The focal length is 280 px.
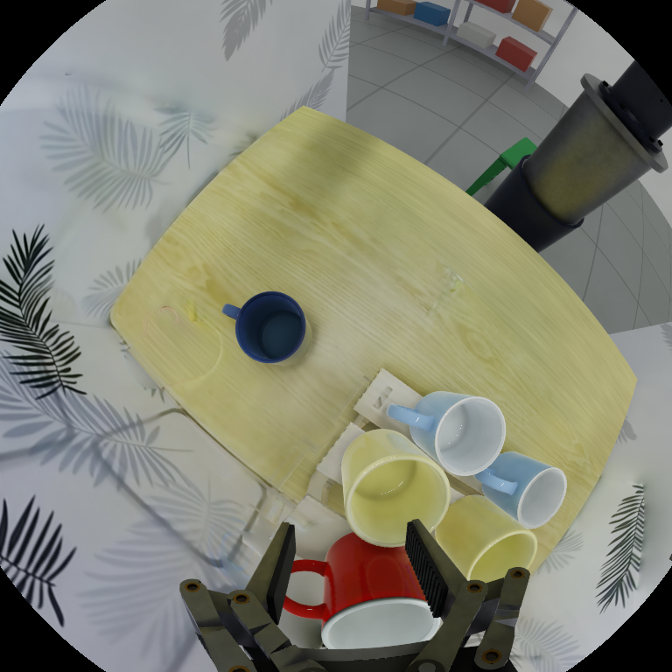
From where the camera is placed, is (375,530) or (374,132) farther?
(374,132)

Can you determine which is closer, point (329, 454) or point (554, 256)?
point (329, 454)

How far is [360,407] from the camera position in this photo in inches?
13.09

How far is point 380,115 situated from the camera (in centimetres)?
131.6

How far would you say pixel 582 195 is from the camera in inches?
11.45

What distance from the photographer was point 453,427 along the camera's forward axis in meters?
0.322

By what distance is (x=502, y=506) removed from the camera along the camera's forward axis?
0.846 feet

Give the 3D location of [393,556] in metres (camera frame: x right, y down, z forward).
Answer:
(0.043, 0.165, 0.162)

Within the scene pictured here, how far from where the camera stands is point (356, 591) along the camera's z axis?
126 millimetres

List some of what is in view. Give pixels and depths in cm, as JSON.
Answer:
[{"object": "pale yellow mug", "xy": [374, 464], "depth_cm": 17.8}, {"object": "light blue mug", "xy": [441, 418], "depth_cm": 23.9}, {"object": "navy blue mug", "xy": [277, 317], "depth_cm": 39.0}]

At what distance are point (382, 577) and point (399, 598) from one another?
2.4 centimetres

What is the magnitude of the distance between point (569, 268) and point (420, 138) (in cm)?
114.6

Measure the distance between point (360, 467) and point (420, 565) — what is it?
92mm

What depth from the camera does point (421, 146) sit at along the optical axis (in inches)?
50.49

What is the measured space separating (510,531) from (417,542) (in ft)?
0.470

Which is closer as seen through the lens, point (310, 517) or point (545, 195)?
point (310, 517)

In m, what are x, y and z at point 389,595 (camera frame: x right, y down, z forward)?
(0.033, 0.157, 0.116)

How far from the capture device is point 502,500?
0.846 ft
